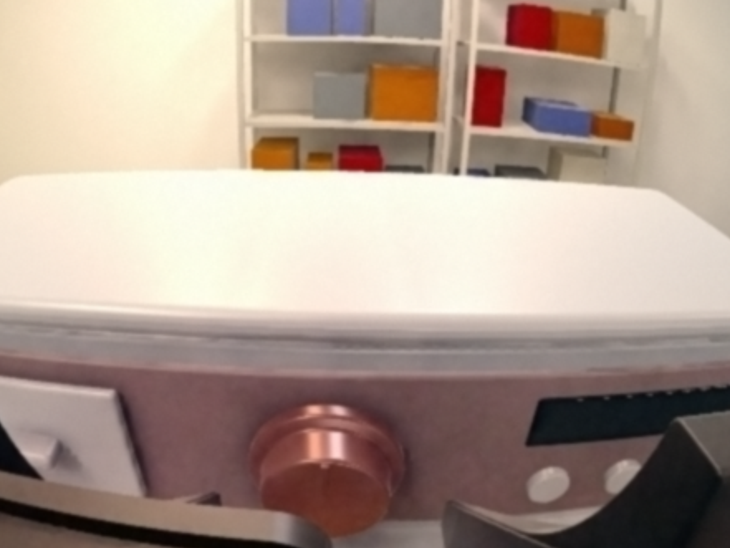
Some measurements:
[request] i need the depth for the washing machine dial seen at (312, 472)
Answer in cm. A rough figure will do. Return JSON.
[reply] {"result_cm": 14}
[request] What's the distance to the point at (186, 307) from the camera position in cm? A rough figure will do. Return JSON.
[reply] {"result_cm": 14}
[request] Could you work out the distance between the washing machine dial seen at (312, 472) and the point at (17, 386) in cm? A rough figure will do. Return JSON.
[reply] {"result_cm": 10}
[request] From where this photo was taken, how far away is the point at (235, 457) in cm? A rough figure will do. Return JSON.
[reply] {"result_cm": 16}
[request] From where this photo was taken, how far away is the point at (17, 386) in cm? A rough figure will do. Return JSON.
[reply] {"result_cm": 14}
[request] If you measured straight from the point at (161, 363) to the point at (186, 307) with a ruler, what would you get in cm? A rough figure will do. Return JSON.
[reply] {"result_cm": 2}
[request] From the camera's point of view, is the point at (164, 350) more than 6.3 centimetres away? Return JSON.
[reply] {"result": true}
